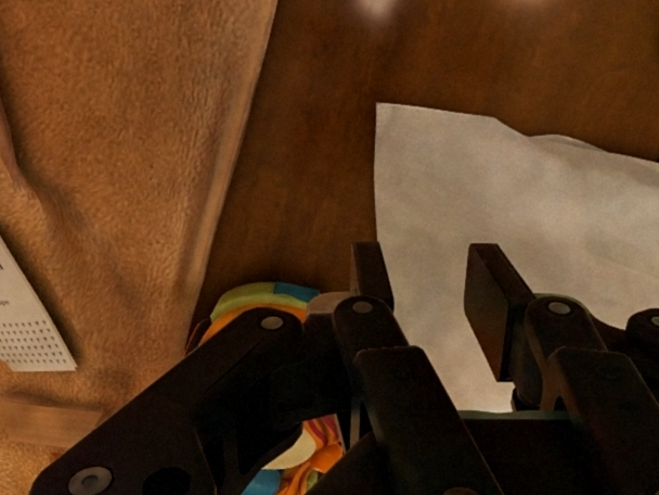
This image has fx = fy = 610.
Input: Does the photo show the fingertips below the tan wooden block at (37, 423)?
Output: no
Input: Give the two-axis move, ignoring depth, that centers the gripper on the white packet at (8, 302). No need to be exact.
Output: 0.17 m left; 0.06 m down
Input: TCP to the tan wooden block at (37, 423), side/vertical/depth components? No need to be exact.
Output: 0.17 m left; 0.13 m down; 0.09 m forward
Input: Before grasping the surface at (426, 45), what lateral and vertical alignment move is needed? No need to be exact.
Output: 0.02 m right; 0.05 m up
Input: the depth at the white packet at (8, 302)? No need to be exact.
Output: 0.28 m
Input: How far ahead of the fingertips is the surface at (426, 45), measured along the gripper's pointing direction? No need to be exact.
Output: 0.13 m
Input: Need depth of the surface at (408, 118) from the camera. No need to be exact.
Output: 0.27 m
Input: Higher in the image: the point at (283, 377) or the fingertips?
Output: the fingertips
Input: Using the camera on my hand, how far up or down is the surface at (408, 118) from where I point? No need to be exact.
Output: 0.02 m up
